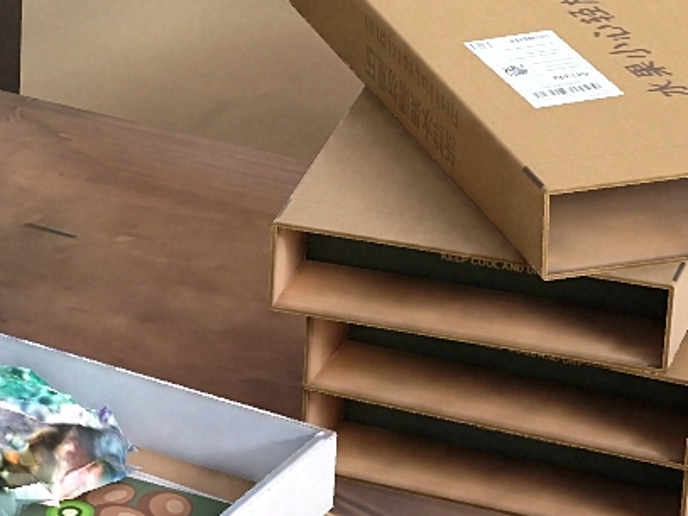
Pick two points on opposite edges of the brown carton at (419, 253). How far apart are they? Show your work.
Actual size ≈ 29.9 cm
Edge pixels: (297, 186), (630, 368)
Size in pixels = √((630 - 297)² + (368 - 186)²) = 379 px
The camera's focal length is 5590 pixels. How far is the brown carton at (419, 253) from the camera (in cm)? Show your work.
Depth = focal length × actual size / size in pixels = 5590 × 29.9 / 379 = 441.0 cm
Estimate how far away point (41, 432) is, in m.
4.350
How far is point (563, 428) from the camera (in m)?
4.329
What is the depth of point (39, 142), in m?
4.969
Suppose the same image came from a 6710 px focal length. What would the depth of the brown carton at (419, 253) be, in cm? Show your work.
Depth = focal length × actual size / size in pixels = 6710 × 29.9 / 379 = 529.4 cm
